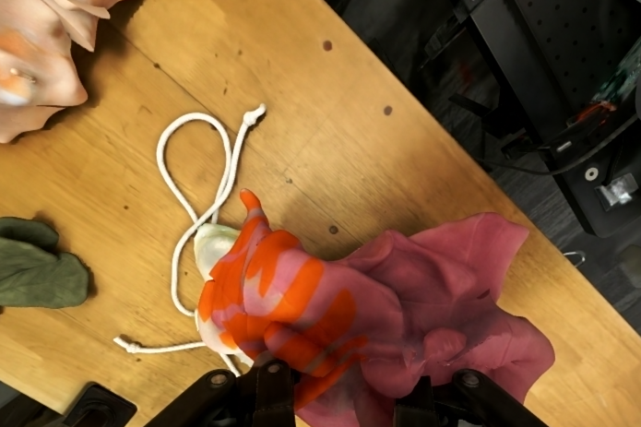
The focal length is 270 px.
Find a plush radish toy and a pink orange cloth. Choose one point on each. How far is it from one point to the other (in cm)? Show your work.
Plush radish toy: pixel (59, 278), depth ≈ 29.3 cm
Pink orange cloth: pixel (355, 368), depth ≈ 11.5 cm
Offset in the image plane ≈ 31.2 cm
Depth offset = 29.3 - 11.5 = 17.8 cm
Straight-line distance = √(offset in the image plane² + depth offset²) = √(31.2² + 17.8²) = 35.9 cm
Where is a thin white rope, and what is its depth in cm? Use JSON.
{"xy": [232, 161], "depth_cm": 26.6}
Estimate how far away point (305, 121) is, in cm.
26.7
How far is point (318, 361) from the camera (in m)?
0.11
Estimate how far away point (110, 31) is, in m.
0.25
